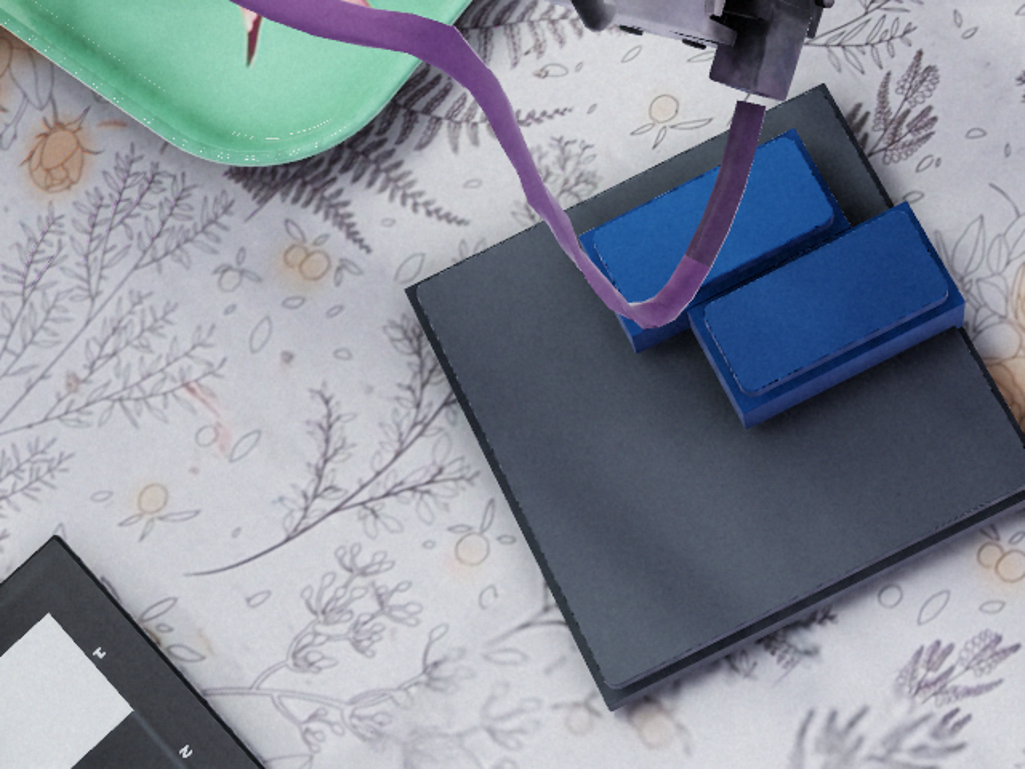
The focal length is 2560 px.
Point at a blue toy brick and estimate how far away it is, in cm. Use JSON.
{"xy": [907, 295], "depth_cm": 65.3}
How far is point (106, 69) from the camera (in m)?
0.729
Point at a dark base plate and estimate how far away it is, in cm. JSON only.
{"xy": [612, 458], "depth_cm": 67.0}
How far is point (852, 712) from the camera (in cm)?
65.8
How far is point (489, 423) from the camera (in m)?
0.678
